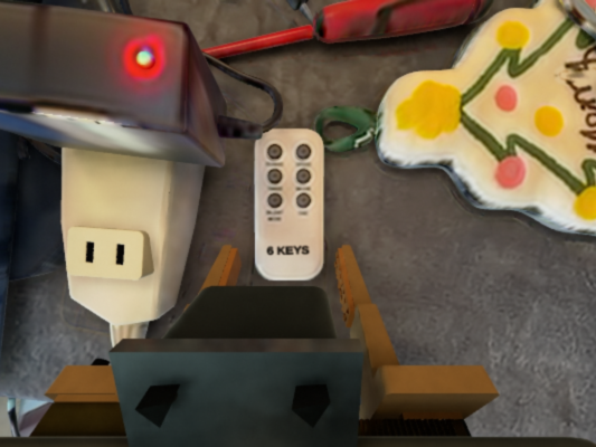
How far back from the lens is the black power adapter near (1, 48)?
~5.4 centimeters.
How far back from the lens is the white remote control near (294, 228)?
~12.5 centimeters.
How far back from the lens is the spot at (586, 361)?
~13.2 centimeters.
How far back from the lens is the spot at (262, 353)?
~2.4 centimeters.
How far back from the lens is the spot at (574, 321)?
~13.1 centimeters.
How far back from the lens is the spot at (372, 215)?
~13.0 centimeters.
